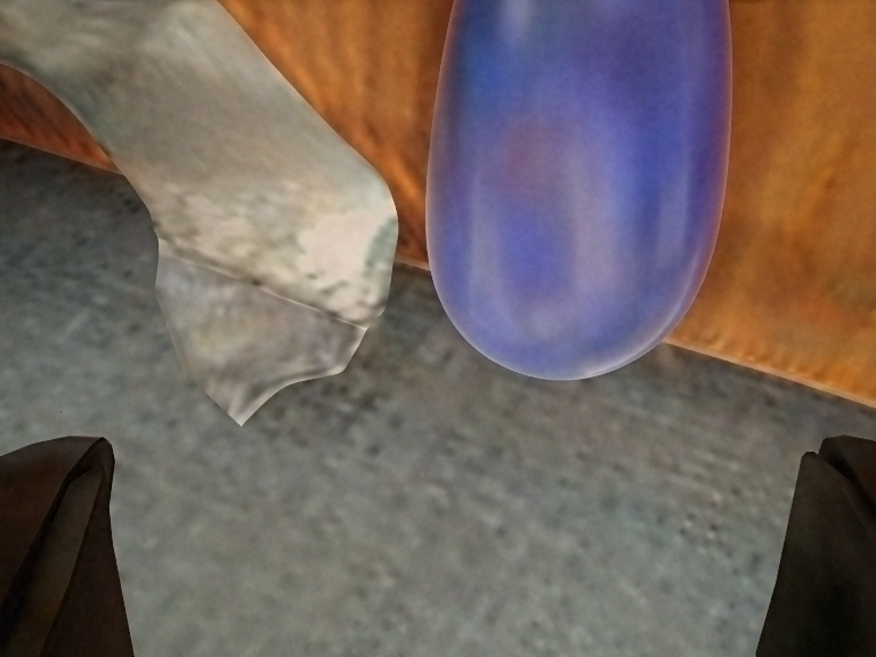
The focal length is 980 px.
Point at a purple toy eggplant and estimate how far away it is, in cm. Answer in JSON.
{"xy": [595, 92], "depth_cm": 10.4}
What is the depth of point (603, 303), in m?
0.119
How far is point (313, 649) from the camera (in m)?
0.154
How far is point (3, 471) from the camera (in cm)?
6.5
